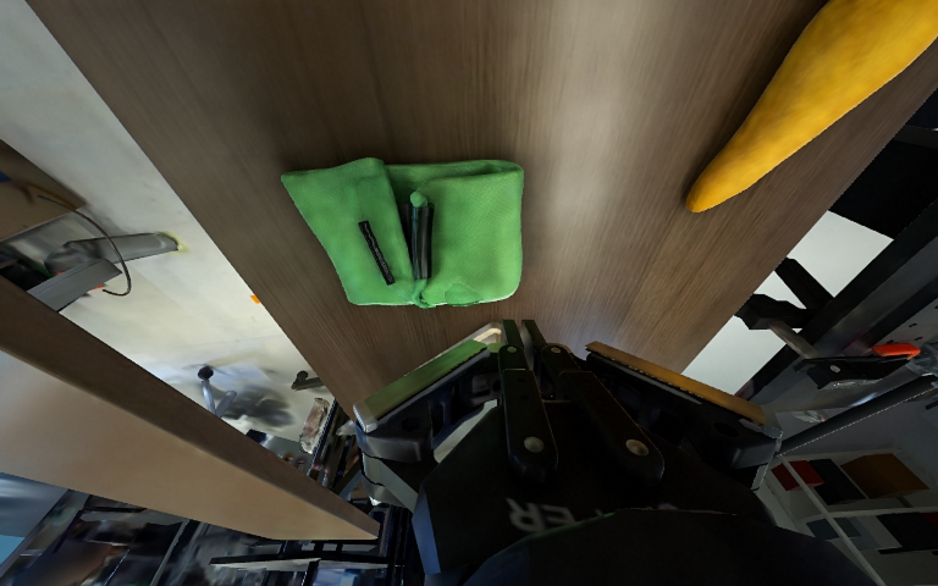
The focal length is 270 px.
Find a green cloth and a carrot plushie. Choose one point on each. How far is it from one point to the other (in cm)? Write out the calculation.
Green cloth: pixel (476, 238), depth: about 17.4 cm
Carrot plushie: pixel (815, 94), depth: about 12.4 cm
Offset across the image: about 16.3 cm
Depth offset = 17.4 - 12.4 = 5.0 cm
Straight-line distance = sqrt(offset across the image^2 + depth offset^2) = sqrt(16.3^2 + 5.0^2) = 17.0 cm
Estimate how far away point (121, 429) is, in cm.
12.1
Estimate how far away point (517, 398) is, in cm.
8.5
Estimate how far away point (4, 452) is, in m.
0.14
